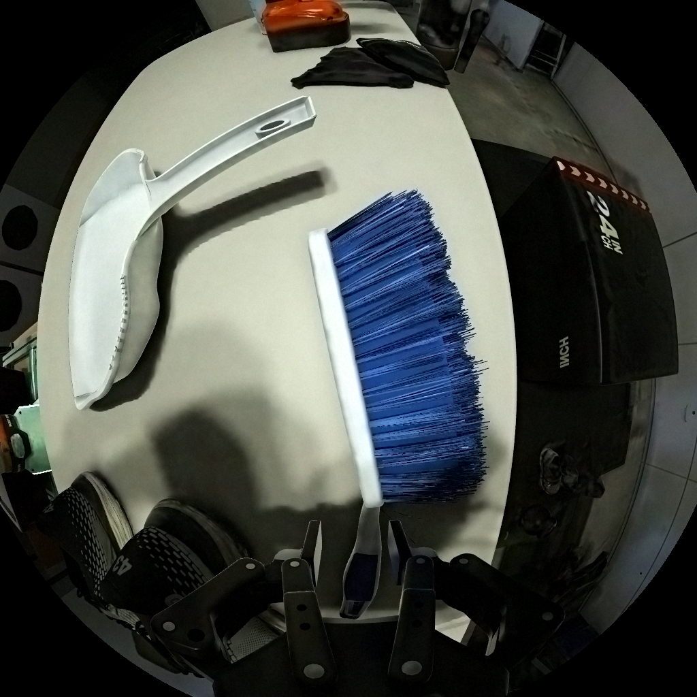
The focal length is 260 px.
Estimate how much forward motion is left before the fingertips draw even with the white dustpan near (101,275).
3.7 cm ahead.
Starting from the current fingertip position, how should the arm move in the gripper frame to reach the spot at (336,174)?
Head 1.3 cm to the left, 24.1 cm up and 2.0 cm forward.
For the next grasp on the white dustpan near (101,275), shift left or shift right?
Confirmed: left.
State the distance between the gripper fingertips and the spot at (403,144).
Around 27.8 cm to the spot at (403,144).
